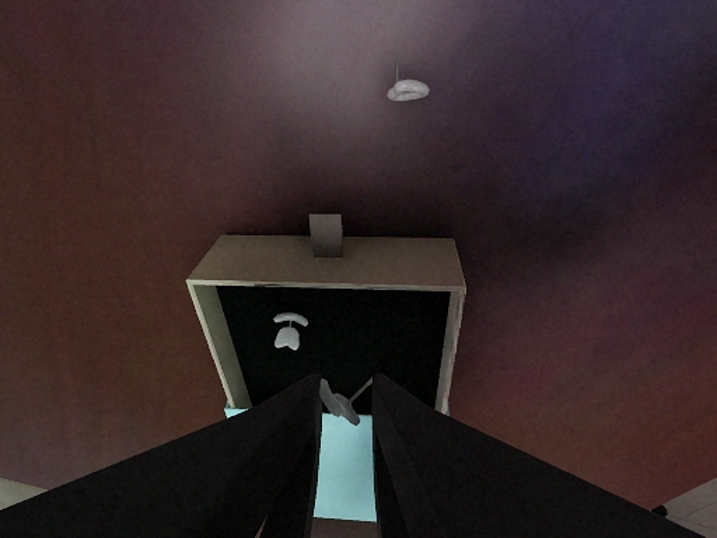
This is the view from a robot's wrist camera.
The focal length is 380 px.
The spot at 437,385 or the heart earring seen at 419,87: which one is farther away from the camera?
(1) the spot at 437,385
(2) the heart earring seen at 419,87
1
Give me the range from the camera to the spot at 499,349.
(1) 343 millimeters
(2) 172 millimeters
2
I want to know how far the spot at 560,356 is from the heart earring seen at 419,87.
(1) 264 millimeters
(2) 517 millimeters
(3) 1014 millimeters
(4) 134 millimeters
4
